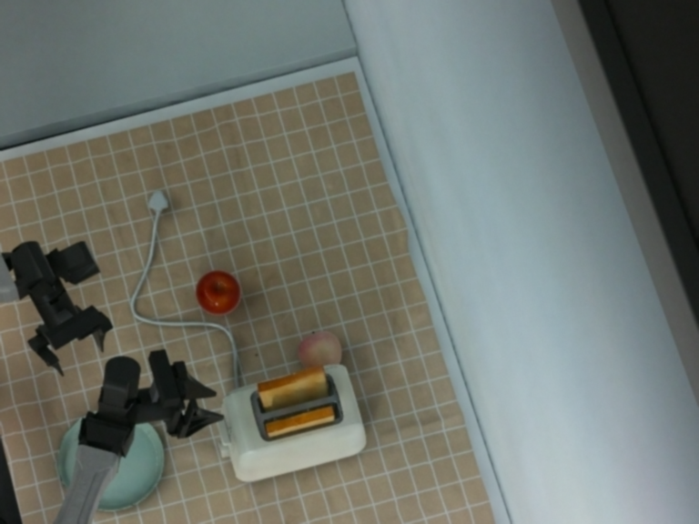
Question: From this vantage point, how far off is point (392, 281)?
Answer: About 4.39 m.

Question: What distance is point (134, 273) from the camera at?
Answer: Maybe 4.38 m.

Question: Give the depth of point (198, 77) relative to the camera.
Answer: Estimated at 4.50 m.

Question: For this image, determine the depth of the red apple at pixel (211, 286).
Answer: Its depth is about 4.30 m.

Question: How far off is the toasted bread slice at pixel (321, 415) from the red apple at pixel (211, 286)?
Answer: About 0.37 m, straight-line.

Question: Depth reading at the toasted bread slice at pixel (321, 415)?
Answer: That's 4.07 m.

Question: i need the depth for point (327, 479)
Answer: The depth is 4.25 m.

